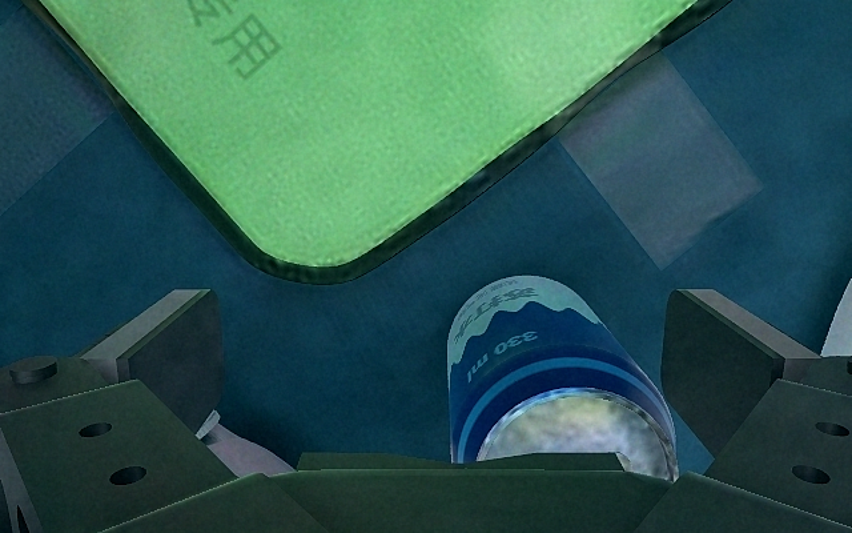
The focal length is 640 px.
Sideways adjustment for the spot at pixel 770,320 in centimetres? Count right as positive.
14.7
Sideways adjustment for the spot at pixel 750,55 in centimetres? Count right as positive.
12.6
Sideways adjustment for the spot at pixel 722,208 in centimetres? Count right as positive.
12.1
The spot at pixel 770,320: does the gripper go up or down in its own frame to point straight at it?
down
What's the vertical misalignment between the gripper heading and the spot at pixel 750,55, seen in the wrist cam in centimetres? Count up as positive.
6.4
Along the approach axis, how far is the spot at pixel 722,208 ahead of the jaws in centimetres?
14.4
